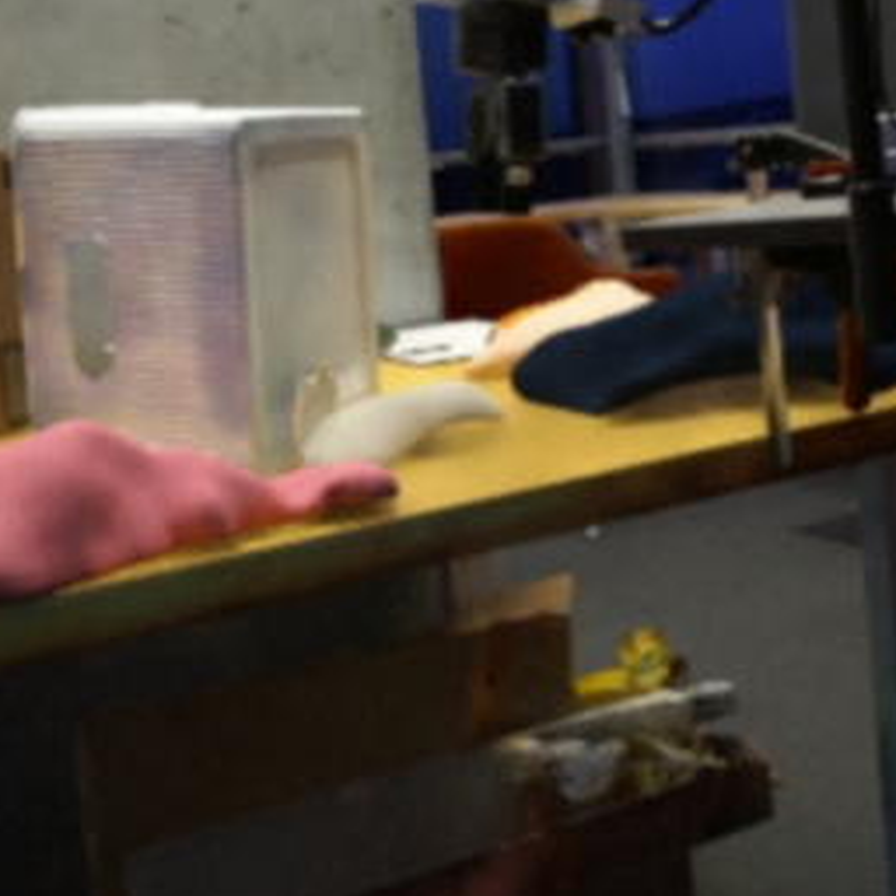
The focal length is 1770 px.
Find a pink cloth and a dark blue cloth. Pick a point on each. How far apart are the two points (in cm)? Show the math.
Pink cloth: pixel (29, 540), depth ~ 102.3 cm
Dark blue cloth: pixel (677, 341), depth ~ 145.5 cm
Gap in the image plane ~ 40.6 cm
Depth gap = 145.5 - 102.3 = 43.2 cm
Distance = sqrt(gap in the image plane**2 + depth gap**2) = sqrt(40.6**2 + 43.2**2) = 59.3 cm
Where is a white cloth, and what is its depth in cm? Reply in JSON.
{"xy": [393, 425], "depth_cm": 133.8}
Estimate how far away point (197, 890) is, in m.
1.719
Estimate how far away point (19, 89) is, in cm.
191.1
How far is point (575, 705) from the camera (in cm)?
209.3
